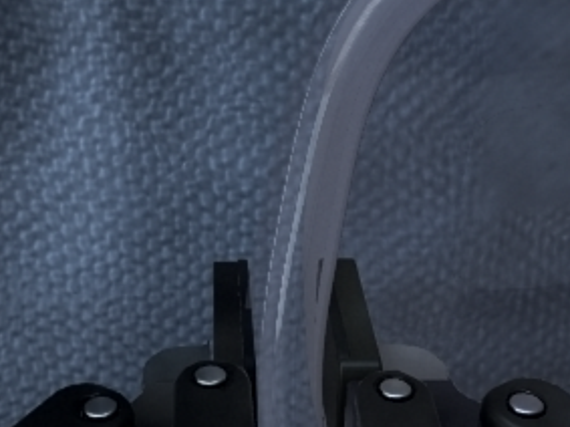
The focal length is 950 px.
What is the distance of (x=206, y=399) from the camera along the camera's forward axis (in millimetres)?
145

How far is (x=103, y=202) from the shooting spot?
0.806 feet

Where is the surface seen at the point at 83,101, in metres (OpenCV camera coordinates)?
(-0.050, -0.028, 0.234)

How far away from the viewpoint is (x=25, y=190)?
239 millimetres

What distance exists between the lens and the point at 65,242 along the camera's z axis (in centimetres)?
24.7

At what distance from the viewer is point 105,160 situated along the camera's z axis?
242mm

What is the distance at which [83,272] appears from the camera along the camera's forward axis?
25.1 centimetres

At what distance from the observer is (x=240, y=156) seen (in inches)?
9.90

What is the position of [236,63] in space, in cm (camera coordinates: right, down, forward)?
(-1.2, -3.8, 24.2)

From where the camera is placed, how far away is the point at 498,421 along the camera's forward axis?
0.144 metres

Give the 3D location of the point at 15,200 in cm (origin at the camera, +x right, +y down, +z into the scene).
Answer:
(-6.9, -0.3, 23.9)

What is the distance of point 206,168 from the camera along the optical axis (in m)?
0.250
